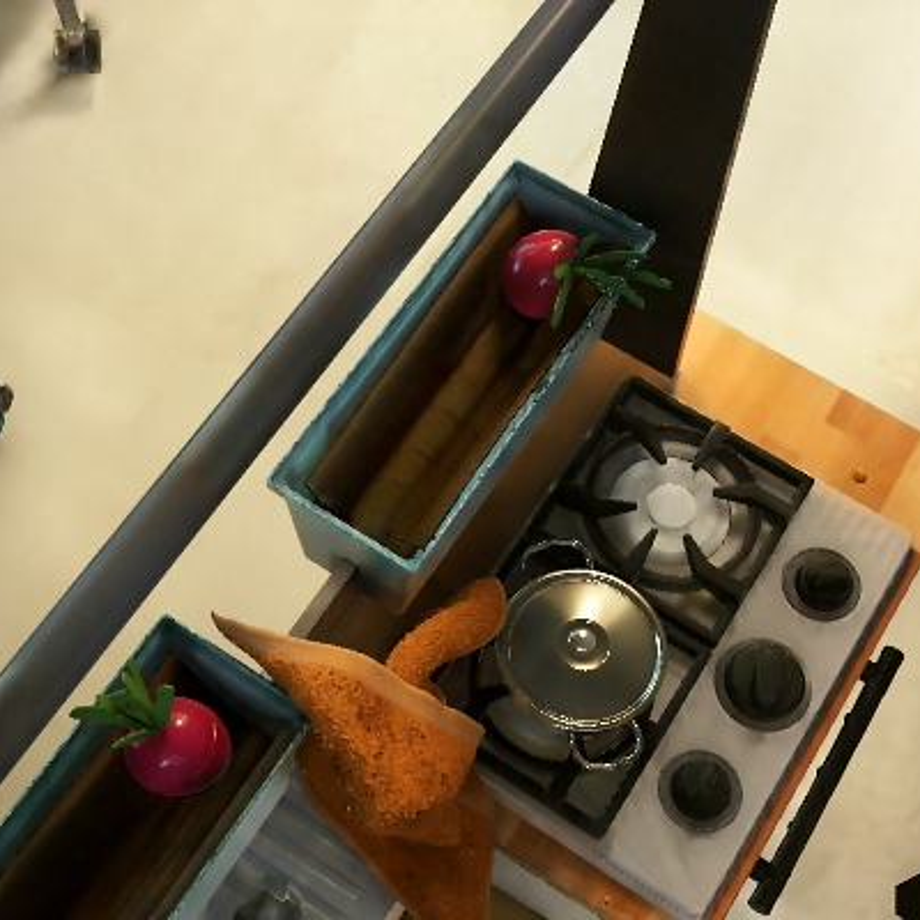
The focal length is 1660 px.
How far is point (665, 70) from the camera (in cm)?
89.8
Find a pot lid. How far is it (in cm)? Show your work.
Location: (560, 633)
Edges: (497, 649), (667, 649)
Apparent size = 667 − 497 = 170 px
True size ≈ 9.9 cm
Depth = focal length × true size ÷ apparent size = 1660 × 9.9 ÷ 170 = 96.7 cm
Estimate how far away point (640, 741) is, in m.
0.951
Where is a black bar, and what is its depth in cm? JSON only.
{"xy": [817, 796], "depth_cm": 106.7}
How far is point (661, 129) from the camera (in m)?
0.938
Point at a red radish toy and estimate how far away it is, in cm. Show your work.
Location: (162, 760)
Edges: (126, 764), (189, 699)
Apparent size = √((189 − 126)² + (764 − 699)²) = 91 px
True size ≈ 4.5 cm
Depth = focal length × true size ÷ apparent size = 1660 × 4.5 ÷ 91 = 82.1 cm
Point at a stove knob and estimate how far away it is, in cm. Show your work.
Location: (755, 675)
Edges: (724, 683), (805, 683)
Apparent size = 805 − 724 = 81 px
True size ≈ 4.9 cm
Depth = focal length × true size ÷ apparent size = 1660 × 4.9 ÷ 81 = 100.4 cm
